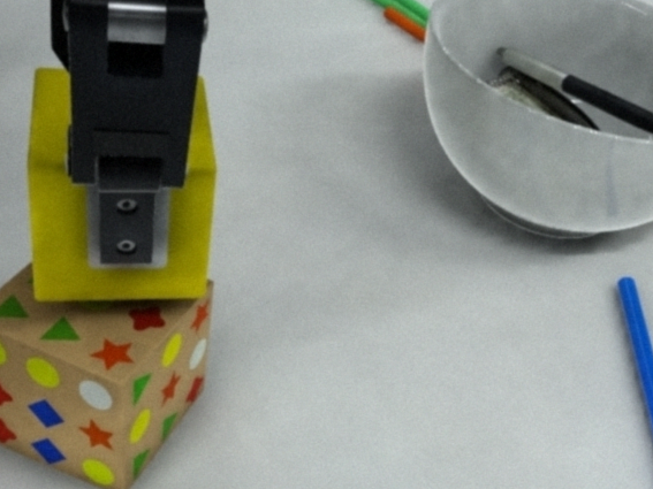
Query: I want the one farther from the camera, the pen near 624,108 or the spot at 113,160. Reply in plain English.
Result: The pen near 624,108 is more distant.
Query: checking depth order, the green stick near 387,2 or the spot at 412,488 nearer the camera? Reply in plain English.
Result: The spot at 412,488 is closest.
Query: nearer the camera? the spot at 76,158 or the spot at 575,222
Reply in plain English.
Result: The spot at 76,158, by the look of it.
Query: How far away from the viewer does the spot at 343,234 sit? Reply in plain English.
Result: Somewhere near 44.6 cm.
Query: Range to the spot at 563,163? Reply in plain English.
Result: About 39.6 cm.
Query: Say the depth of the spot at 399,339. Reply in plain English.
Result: 39.8 cm.
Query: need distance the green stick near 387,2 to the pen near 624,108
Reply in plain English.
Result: I get 24.1 cm.
